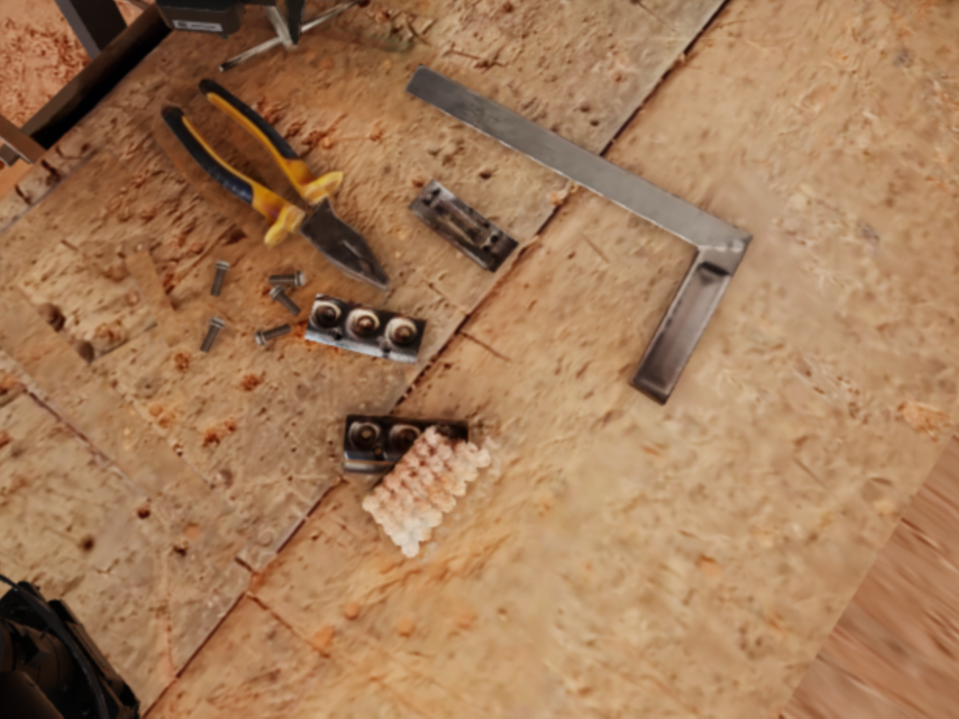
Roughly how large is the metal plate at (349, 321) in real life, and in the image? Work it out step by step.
True size ≈ 8.4 cm
Endpoints: (311, 315), (421, 343)
Size in pixels = √((421 - 311)² + (343 - 315)²) = 114 px
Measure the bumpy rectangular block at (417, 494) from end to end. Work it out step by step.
True size ≈ 8.0 cm
Endpoints: (384, 531), (465, 442)
Size in pixels = √((465 - 384)² + (531 - 442)²) = 120 px
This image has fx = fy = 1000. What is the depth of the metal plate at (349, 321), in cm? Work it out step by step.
Distance = focal length · true size / size in pixels = 1000 · 8.4 / 114 = 73.7 cm
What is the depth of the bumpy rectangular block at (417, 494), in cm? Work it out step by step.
Distance = focal length · true size / size in pixels = 1000 · 8.0 / 120 = 66.7 cm
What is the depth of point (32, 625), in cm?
54.4
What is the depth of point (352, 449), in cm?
70.7
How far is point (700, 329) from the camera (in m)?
0.739
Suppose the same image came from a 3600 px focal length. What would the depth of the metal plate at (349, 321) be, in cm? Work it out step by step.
Distance = focal length · true size / size in pixels = 3600 · 8.4 / 114 = 265.3 cm
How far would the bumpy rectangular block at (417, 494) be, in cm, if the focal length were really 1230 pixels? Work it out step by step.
Distance = focal length · true size / size in pixels = 1230 · 8.0 / 120 = 82.0 cm
